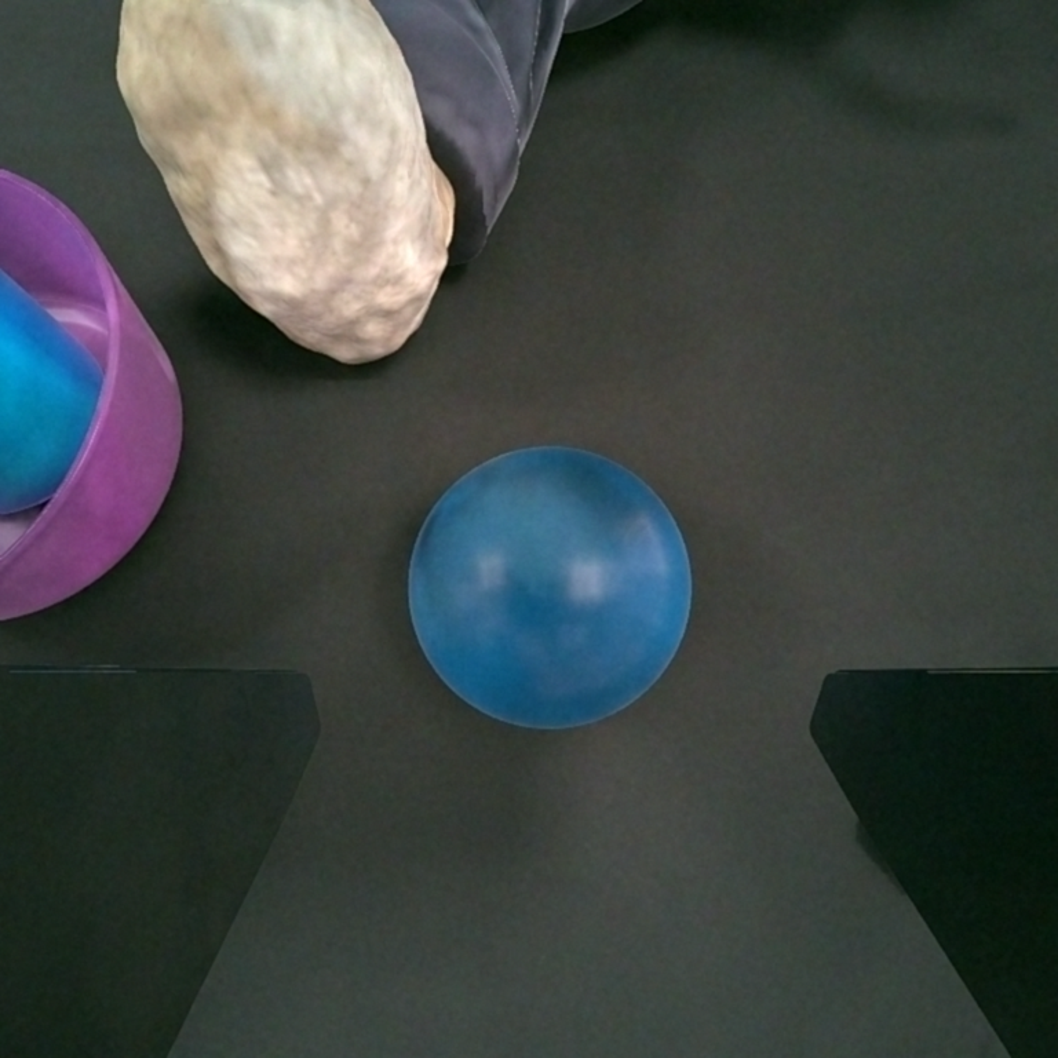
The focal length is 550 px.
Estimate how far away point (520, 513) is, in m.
0.101
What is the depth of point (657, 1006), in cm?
13.5
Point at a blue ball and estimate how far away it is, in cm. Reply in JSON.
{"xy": [569, 564], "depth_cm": 9.7}
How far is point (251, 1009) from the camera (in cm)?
13.6
